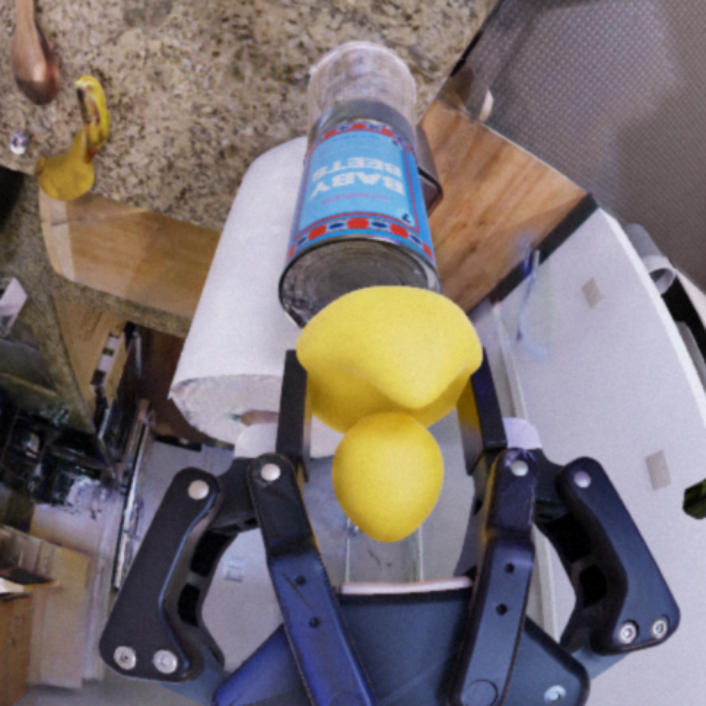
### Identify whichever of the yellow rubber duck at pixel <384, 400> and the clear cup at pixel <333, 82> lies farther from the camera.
The clear cup.

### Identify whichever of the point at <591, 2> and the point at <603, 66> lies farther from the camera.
The point at <603, 66>.

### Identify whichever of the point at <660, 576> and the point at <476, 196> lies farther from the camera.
The point at <476, 196>.

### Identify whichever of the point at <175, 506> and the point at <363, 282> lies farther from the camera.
The point at <363, 282>.

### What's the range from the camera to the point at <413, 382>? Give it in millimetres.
94 mm.

